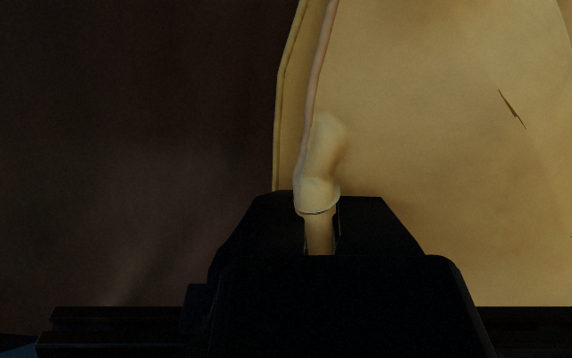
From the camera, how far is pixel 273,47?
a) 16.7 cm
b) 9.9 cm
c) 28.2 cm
a
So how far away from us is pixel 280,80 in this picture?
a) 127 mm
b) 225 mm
a
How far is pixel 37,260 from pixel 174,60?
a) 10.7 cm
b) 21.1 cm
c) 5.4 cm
a
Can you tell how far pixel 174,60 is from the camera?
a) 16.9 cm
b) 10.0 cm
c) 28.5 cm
a
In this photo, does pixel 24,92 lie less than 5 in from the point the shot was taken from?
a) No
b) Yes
a
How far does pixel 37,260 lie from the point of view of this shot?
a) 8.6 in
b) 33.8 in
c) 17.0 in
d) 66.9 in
a
